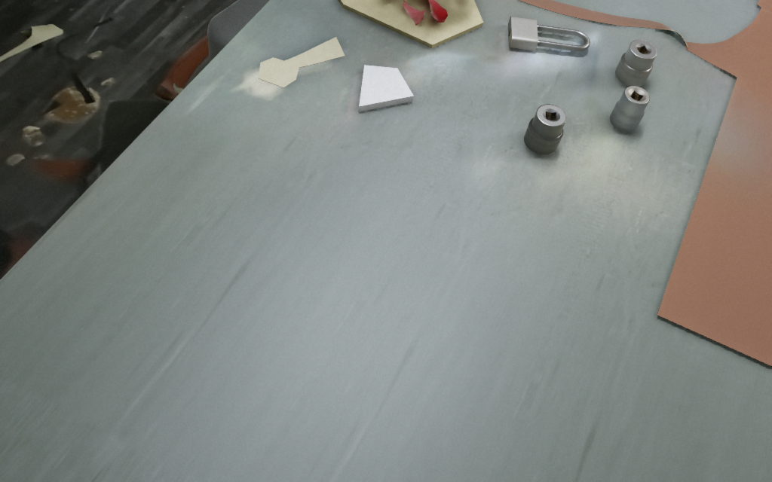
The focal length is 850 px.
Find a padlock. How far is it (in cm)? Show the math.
Pixel: (525, 40)
Opposite edges: (508, 31), (590, 42)
Apparent size = √((590 − 508)² + (42 − 31)²) = 83 px
Physical size ≈ 10.7 cm
Distance from the camera = focal length × physical size / apparent size = 850 × 10.7 / 83 = 109.6 cm
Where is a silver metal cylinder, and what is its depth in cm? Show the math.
Pixel: (636, 103)
Opposite edges: (619, 130), (640, 87)
Apparent size = √((640 − 619)² + (130 − 87)²) = 48 px
Physical size ≈ 5.5 cm
Distance from the camera = focal length × physical size / apparent size = 850 × 5.5 / 48 = 97.4 cm
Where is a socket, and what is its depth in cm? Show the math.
Pixel: (552, 121)
Opposite edges: (535, 152), (556, 105)
Apparent size = √((556 − 535)² + (152 − 105)²) = 51 px
Physical size ≈ 5.7 cm
Distance from the camera = focal length × physical size / apparent size = 850 × 5.7 / 51 = 95.0 cm
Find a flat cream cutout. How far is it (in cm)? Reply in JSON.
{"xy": [286, 77], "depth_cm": 99.2}
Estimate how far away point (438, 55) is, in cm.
104.8
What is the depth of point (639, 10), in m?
1.15
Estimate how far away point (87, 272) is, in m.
0.81
